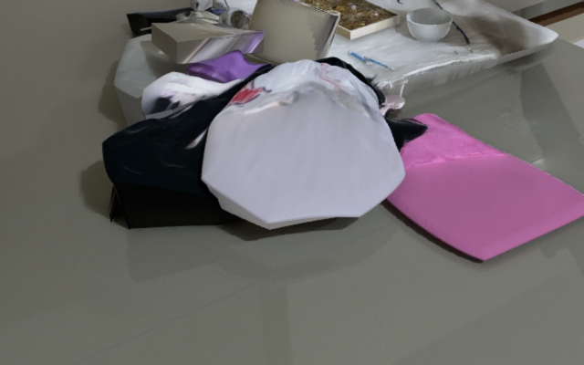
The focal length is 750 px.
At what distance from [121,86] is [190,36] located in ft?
0.453

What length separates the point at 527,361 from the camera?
79.9 centimetres

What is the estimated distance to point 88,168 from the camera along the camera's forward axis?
1.171 m

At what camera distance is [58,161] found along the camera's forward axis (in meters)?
1.194

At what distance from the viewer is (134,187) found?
985 mm

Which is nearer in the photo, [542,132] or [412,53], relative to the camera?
[542,132]

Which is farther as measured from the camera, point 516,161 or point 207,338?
point 516,161

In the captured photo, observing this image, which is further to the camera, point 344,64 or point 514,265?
point 344,64

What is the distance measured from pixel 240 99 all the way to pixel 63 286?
37.1cm

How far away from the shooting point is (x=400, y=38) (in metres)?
1.433

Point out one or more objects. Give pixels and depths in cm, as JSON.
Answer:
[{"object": "pink towel", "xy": [485, 192], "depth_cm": 102.3}, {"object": "white cloth", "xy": [183, 87], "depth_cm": 113.0}, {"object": "beige-brown box", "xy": [190, 40], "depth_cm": 115.9}, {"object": "white bowl", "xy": [415, 21], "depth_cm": 145.7}, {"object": "purple cloth", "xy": [236, 64], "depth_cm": 118.7}]

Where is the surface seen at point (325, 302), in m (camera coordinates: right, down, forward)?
(0.039, 0.142, 0.892)

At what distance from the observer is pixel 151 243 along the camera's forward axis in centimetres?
100.5

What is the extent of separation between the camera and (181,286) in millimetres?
929

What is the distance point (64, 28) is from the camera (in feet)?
5.441

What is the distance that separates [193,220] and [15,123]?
0.472 meters

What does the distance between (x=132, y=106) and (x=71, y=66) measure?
13.92 inches

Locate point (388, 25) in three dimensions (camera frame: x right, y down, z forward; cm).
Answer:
(18.8, -30.7, 147.3)
